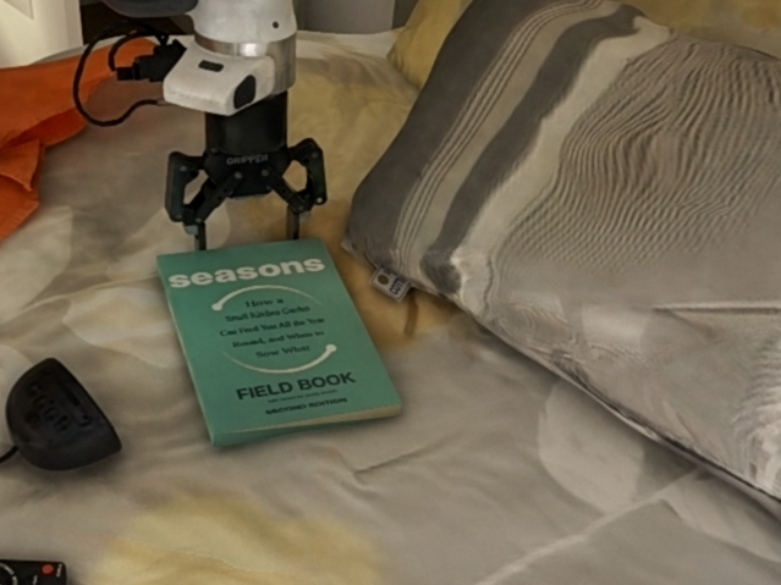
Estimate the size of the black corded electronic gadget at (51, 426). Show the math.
True size ≈ 7.0 cm
Endpoints: (18, 450), (91, 398)
Apparent size = √((91 − 18)² + (450 − 398)²) = 90 px
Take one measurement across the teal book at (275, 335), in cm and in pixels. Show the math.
True size ≈ 16.4 cm
Endpoints: (183, 352), (361, 321)
Apparent size = √((361 − 183)² + (352 − 321)²) = 181 px
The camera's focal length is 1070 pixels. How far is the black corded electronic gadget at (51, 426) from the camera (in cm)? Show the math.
Distance from the camera = focal length × true size ÷ apparent size = 1070 × 7.0 ÷ 90 = 83.2 cm
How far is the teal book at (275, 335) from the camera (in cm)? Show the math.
Distance from the camera = focal length × true size ÷ apparent size = 1070 × 16.4 ÷ 181 = 97.0 cm
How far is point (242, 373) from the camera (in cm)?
90.2
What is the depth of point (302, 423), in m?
0.876
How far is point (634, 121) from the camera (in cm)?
89.4
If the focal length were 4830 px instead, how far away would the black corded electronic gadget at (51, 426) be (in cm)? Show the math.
Distance from the camera = focal length × true size ÷ apparent size = 4830 × 7.0 ÷ 90 = 375.7 cm
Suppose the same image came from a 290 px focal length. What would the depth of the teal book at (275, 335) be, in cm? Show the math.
Distance from the camera = focal length × true size ÷ apparent size = 290 × 16.4 ÷ 181 = 26.3 cm
